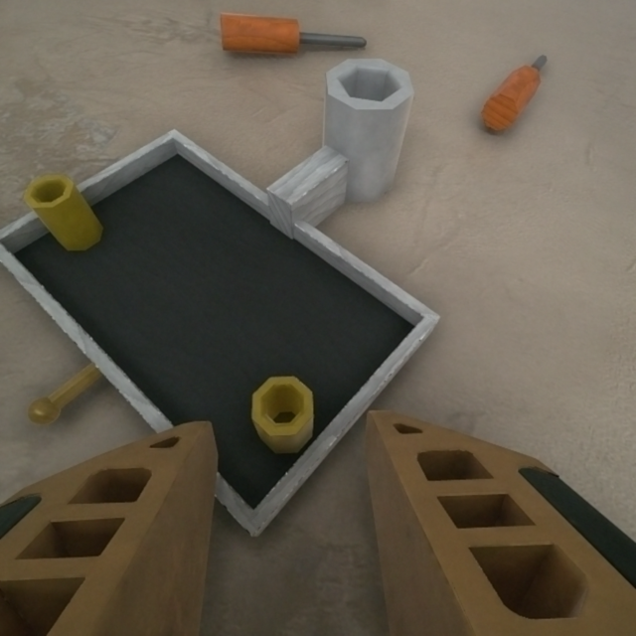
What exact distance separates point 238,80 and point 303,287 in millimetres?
137

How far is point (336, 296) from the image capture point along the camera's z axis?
0.141 m

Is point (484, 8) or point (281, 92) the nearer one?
point (281, 92)

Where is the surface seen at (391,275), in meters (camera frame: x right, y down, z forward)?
(0.028, -0.016, 0.152)

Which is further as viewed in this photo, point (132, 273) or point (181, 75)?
point (181, 75)

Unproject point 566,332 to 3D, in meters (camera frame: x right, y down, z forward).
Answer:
(0.088, 0.005, 0.142)

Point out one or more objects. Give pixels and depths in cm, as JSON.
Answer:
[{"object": "white-framed black tray", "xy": [249, 284], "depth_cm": 14.2}, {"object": "pin", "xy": [255, 28], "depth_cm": 20.5}]

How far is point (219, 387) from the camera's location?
0.124 m

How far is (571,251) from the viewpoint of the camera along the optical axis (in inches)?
6.28

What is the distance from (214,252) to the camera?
0.489ft

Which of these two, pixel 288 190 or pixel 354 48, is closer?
pixel 288 190

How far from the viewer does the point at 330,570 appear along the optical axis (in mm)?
105

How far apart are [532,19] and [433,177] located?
6.50 inches

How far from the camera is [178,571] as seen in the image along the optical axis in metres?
0.067

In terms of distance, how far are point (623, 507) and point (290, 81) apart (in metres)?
0.227

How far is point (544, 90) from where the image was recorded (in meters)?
0.213

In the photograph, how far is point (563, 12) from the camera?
255mm

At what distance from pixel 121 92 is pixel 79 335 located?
0.146 m
